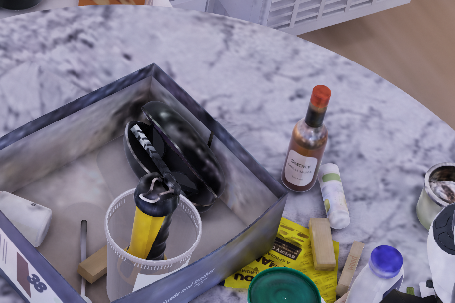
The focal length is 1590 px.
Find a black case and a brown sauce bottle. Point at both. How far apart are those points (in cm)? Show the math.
Black case: at (171, 121), depth ≈ 204.8 cm
Brown sauce bottle: at (298, 176), depth ≈ 210.9 cm
Gap in the image plane ≈ 18.1 cm
Depth gap = 210.9 − 204.8 = 6.1 cm
Straight-line distance = √(gap in the image plane² + depth gap²) = √(18.1² + 6.1²) = 19.1 cm
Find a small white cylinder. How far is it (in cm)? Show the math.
Position in the image: (332, 172)
Edges: (323, 198), (344, 193)
Apparent size = √((344 − 323)² + (198 − 193)²) = 22 px
Physical size ≈ 2.8 cm
Depth = focal length × physical size / apparent size = 1590 × 2.8 / 22 = 202.4 cm
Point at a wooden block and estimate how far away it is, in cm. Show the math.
Position in the image: (319, 246)
Edges: (311, 245), (332, 242)
Apparent size = √((332 − 311)² + (245 − 242)²) = 21 px
Physical size ≈ 2.8 cm
Depth = focal length × physical size / apparent size = 1590 × 2.8 / 21 = 212.0 cm
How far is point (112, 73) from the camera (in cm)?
222.6
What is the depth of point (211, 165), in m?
2.02
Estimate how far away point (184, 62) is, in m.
2.26
